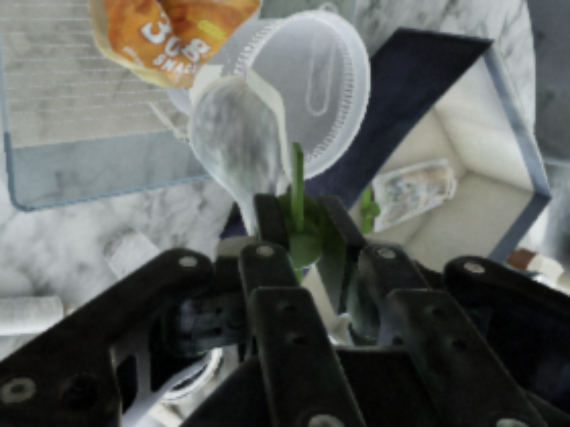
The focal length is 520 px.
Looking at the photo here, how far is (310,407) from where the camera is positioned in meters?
0.075

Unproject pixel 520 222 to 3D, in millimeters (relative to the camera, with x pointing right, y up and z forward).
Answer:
(281, -8, 694)

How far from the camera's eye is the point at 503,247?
0.690 m

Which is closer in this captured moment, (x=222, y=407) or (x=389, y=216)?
(x=222, y=407)

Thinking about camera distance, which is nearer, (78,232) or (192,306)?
(192,306)

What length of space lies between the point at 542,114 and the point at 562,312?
1.158 metres

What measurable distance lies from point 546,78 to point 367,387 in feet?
3.861

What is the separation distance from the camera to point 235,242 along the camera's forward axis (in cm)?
13.9

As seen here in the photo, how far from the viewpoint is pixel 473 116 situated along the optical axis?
640 millimetres

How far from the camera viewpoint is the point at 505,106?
585mm

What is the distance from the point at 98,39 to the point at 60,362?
1.068 feet

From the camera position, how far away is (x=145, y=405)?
0.107 metres

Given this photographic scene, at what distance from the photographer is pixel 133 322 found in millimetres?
96

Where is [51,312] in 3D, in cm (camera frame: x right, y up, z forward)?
(-19.9, -8.4, 42.3)

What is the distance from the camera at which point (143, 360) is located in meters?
0.102

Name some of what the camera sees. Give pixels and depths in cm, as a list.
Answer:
- orange snack bag (137, 3): 33.0 cm
- white tube (11, 320): 39.9 cm

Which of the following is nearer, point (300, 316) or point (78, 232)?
point (300, 316)

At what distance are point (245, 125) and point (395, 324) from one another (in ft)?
0.421
